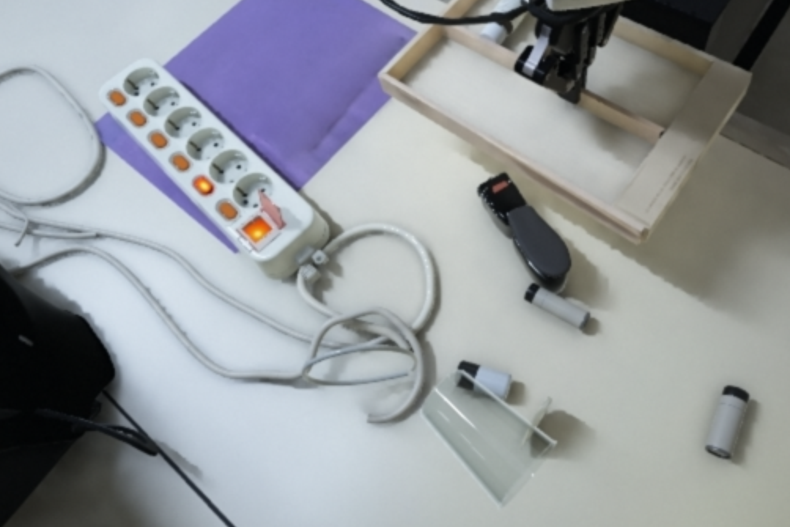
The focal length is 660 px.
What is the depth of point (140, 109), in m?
0.704
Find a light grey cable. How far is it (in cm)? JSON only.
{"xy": [117, 235], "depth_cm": 67.8}
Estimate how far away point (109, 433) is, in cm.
51.8
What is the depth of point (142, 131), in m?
0.690
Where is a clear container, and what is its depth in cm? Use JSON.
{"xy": [477, 406], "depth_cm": 51.6}
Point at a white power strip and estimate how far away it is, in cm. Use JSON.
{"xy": [167, 115], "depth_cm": 69.8}
